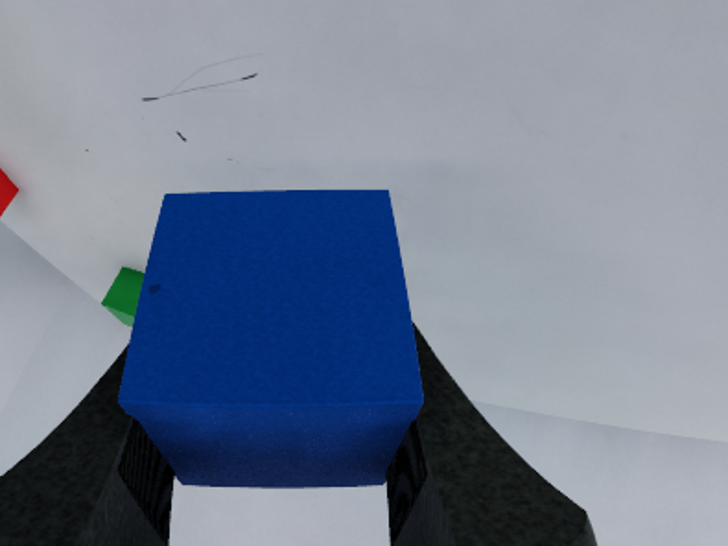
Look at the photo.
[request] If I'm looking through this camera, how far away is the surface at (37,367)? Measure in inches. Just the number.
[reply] 28.1
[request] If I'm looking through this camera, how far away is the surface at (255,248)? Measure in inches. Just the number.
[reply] 3.8
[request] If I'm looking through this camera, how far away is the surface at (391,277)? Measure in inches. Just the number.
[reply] 3.7
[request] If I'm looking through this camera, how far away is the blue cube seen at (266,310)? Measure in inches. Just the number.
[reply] 3.4
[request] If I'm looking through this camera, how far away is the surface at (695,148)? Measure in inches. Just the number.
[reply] 6.3
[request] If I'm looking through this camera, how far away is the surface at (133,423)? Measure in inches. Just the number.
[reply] 3.0
